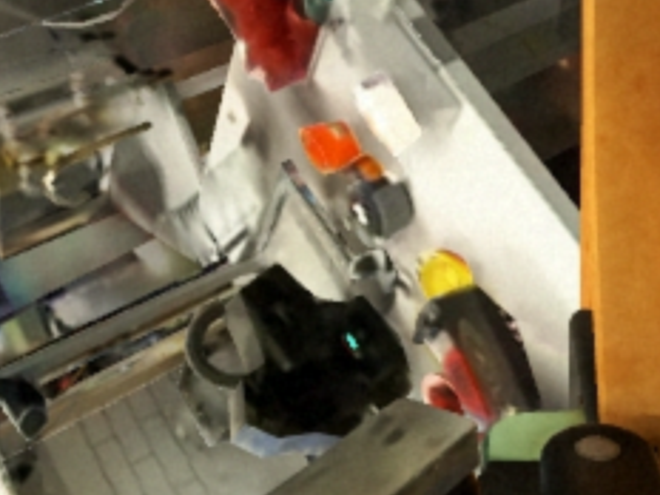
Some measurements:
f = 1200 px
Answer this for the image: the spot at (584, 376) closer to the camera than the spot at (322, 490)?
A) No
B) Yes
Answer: A)
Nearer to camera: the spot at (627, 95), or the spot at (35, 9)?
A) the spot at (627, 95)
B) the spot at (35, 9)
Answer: A)
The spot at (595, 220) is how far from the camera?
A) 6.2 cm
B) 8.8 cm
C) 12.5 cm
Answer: C)
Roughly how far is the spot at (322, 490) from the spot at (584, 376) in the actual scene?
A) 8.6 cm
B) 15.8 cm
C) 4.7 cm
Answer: C)
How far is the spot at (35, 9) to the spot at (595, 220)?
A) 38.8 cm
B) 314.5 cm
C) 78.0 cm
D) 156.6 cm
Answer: D)
